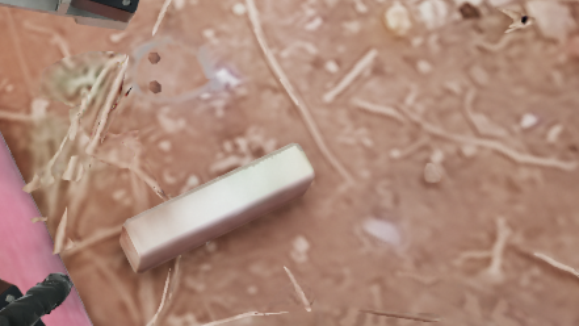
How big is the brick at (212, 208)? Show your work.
Real size ≈ 11.3 cm
Endpoints: (123, 251), (309, 162)
Apparent size = sqrt((309 - 123)^2 + (251 - 162)^2) = 206 px
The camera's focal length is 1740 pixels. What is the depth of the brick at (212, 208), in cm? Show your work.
Distance from the camera = focal length * real size / apparent size = 1740 * 11.3 / 206 = 95.4 cm
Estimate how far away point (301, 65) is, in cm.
102.1
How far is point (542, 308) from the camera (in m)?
0.962
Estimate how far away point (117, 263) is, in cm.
96.8
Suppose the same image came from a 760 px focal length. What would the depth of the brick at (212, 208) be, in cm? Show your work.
Distance from the camera = focal length * real size / apparent size = 760 * 11.3 / 206 = 41.7 cm
